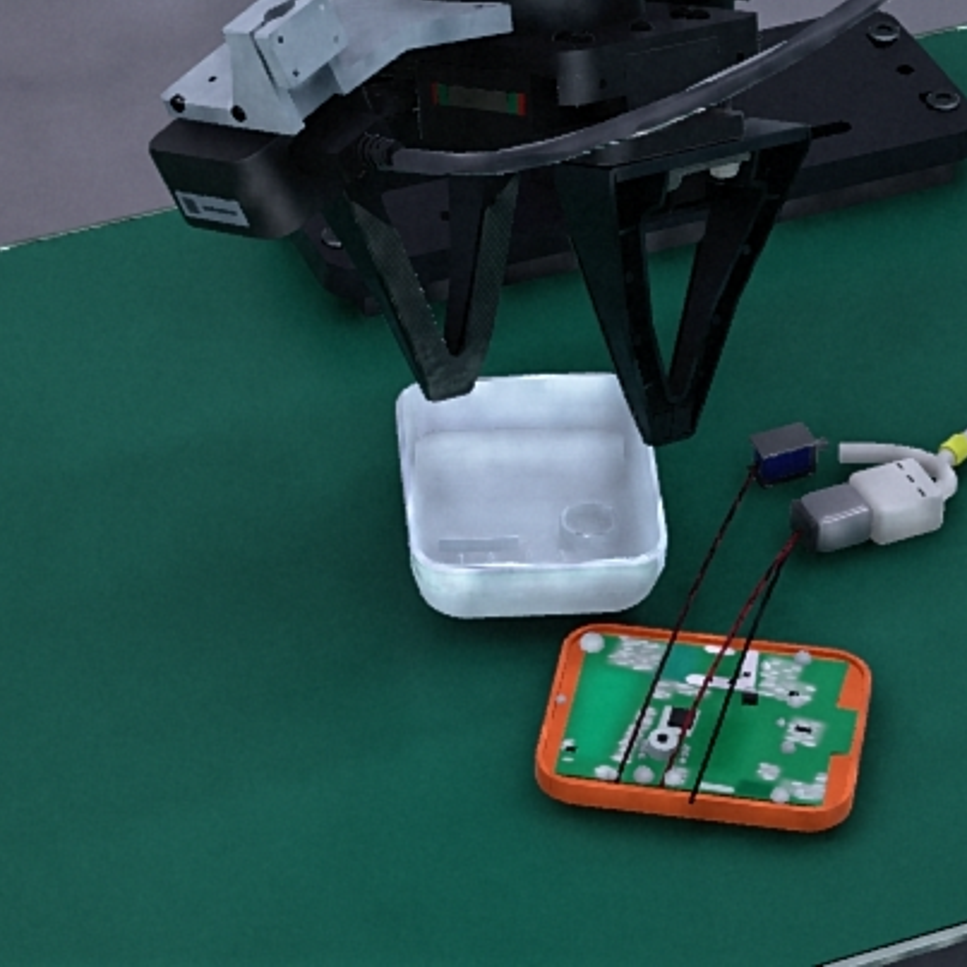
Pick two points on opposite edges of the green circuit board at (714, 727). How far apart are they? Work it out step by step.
True size ≈ 7.8 cm
Edges: (547, 708), (861, 745)
Size in pixels = sqrt((861 - 547)^2 + (745 - 708)^2) = 316 px
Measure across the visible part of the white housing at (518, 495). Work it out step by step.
True size ≈ 6.6 cm
Edges: (405, 503), (659, 487)
Size in pixels = sqrt((659 - 405)^2 + (503 - 487)^2) = 255 px
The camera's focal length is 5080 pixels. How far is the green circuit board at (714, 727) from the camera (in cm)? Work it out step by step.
Depth = focal length * true size / size in pixels = 5080 * 7.8 / 316 = 125.4 cm
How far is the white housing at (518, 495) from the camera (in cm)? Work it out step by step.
Depth = focal length * true size / size in pixels = 5080 * 6.6 / 255 = 131.5 cm
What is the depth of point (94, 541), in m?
1.318
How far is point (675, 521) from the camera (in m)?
1.328
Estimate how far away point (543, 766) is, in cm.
123.4
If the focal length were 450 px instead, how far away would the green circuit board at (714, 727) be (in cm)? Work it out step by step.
Depth = focal length * true size / size in pixels = 450 * 7.8 / 316 = 11.1 cm
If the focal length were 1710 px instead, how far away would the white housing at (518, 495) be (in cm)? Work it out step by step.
Depth = focal length * true size / size in pixels = 1710 * 6.6 / 255 = 44.3 cm
